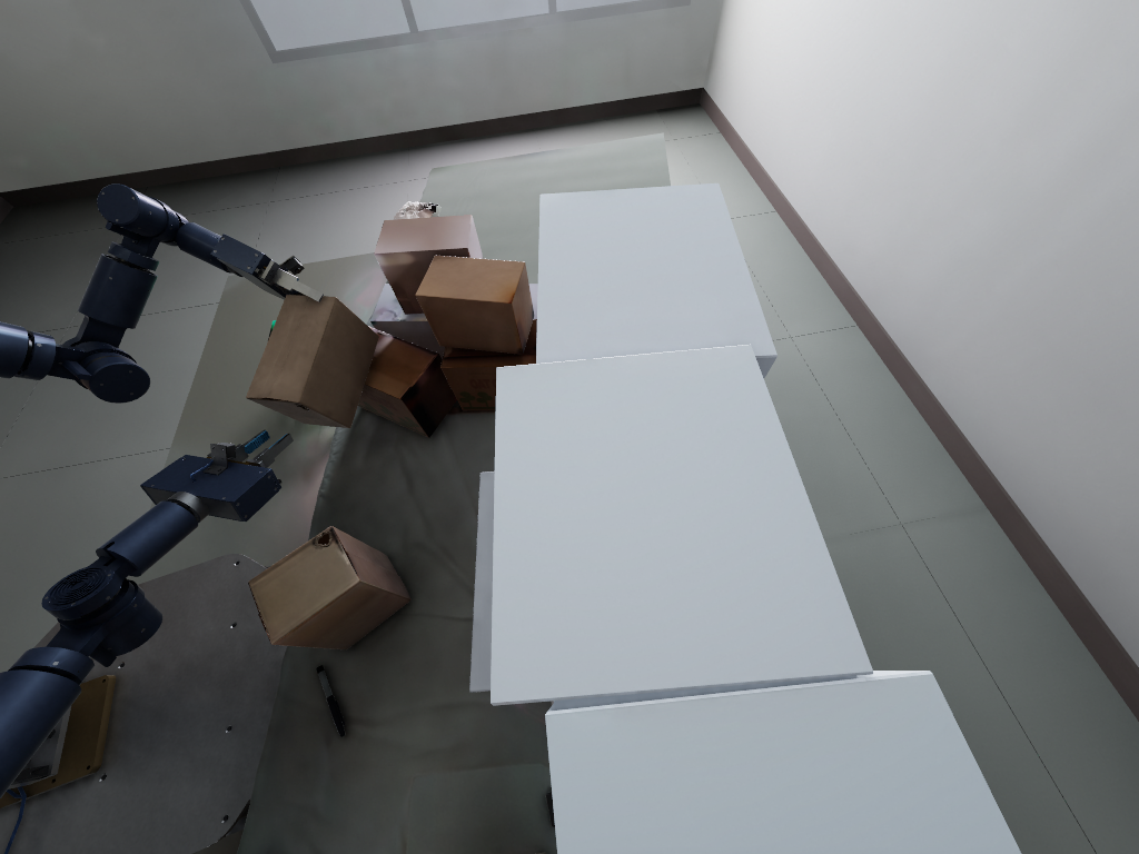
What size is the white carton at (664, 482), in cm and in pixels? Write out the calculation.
Physical span ≈ 33.1 cm
Endpoints: (654, 353), (682, 690)
Span in the image = √((682 - 654)² + (690 - 353)²) = 338 px
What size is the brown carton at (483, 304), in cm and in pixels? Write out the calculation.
Physical span ≈ 22.9 cm
Endpoints: (417, 299), (532, 308)
Span in the image = √((532 - 417)² + (308 - 299)²) = 115 px
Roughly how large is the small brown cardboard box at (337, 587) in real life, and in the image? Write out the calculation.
Physical span ≈ 23.9 cm
Endpoints: (267, 635), (386, 555)
Span in the image = √((386 - 267)² + (635 - 555)²) = 143 px
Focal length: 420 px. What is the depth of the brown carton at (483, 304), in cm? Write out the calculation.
Depth = focal length × physical span / span in the image = 420 × 22.9 / 115 = 83.6 cm
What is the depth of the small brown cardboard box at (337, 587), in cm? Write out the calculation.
Depth = focal length × physical span / span in the image = 420 × 23.9 / 143 = 70.2 cm
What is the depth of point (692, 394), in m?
0.463
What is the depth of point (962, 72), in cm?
120.2
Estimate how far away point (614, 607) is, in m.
0.359
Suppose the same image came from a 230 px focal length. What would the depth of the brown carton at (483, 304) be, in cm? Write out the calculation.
Depth = focal length × physical span / span in the image = 230 × 22.9 / 115 = 45.8 cm
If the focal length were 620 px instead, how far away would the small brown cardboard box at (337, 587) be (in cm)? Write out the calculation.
Depth = focal length × physical span / span in the image = 620 × 23.9 / 143 = 103.6 cm
